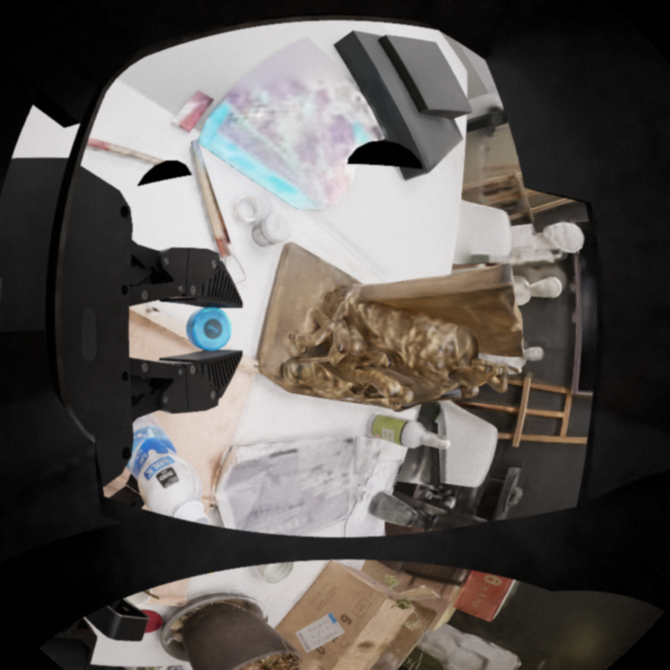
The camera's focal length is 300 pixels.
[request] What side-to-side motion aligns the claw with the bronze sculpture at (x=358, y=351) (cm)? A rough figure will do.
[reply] Right by 10 centimeters.
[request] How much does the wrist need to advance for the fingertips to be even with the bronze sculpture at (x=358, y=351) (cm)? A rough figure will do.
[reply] 30 centimeters.
